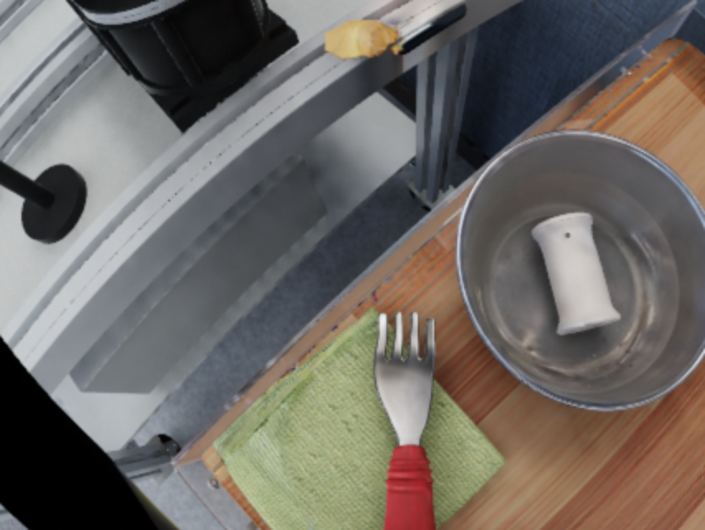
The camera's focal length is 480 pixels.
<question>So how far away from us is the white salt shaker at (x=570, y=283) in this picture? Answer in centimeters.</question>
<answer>19.4</answer>
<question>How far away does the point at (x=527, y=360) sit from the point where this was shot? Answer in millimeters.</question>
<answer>211</answer>
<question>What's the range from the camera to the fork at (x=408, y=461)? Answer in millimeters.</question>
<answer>181</answer>
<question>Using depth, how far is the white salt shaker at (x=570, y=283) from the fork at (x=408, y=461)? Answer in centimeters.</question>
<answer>10.3</answer>
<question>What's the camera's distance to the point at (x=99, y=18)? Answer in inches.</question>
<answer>7.6</answer>
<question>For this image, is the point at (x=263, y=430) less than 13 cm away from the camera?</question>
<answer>No</answer>
